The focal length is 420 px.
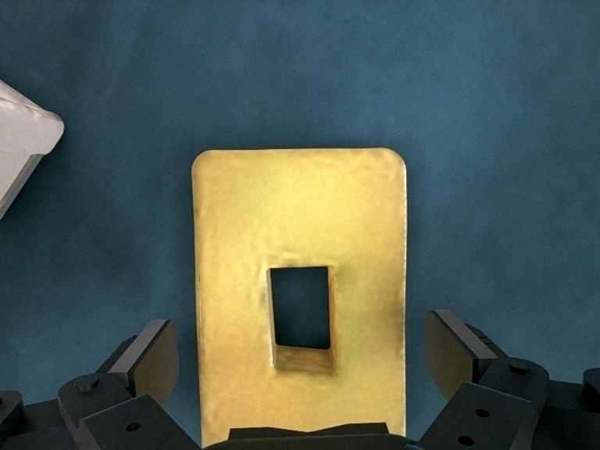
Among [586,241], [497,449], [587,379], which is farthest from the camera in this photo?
[586,241]

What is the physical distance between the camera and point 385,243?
0.140 m

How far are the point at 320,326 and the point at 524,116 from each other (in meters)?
0.115

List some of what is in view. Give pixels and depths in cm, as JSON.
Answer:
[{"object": "yellow block", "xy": [304, 220], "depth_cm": 13.9}]

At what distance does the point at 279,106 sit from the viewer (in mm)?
160

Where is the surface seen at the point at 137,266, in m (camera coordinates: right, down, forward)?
(-0.064, 0.016, 0.163)

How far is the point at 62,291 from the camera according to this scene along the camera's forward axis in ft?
0.537

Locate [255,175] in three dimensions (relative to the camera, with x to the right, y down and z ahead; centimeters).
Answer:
(-1.5, -1.6, 13.7)

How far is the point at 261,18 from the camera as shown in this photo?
157mm

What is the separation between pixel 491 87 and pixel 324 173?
0.260 feet

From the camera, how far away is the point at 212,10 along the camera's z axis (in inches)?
6.15

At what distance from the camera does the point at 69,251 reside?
16.2cm

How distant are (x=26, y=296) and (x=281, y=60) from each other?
0.445 feet

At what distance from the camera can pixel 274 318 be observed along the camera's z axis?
6.56 inches

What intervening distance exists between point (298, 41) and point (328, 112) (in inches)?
1.13

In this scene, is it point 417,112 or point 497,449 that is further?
point 417,112

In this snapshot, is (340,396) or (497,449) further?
(340,396)

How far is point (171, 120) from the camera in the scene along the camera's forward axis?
159 mm
